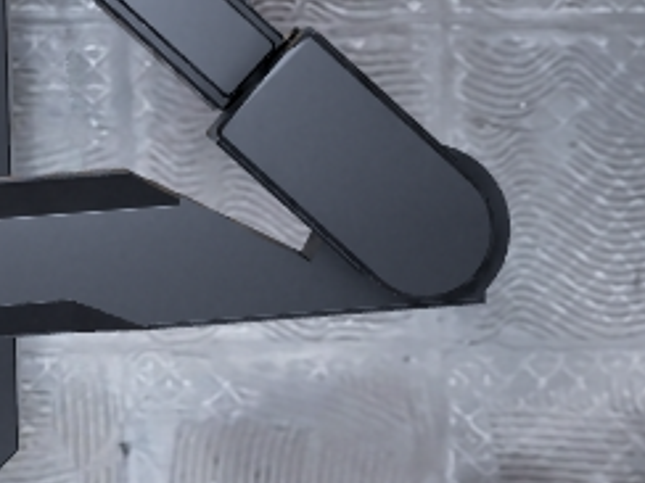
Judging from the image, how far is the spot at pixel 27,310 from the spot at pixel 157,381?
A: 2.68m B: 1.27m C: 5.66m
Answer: B
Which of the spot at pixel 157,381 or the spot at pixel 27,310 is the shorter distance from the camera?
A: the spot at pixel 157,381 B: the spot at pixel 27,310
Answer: B
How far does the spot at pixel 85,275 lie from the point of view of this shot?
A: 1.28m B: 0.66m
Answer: A
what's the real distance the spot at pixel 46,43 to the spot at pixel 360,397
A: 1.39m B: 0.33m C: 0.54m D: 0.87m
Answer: C
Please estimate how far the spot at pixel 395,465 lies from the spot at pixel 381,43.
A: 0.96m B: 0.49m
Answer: B
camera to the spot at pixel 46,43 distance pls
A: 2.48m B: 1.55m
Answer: A
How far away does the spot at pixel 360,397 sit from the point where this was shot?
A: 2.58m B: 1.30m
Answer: A
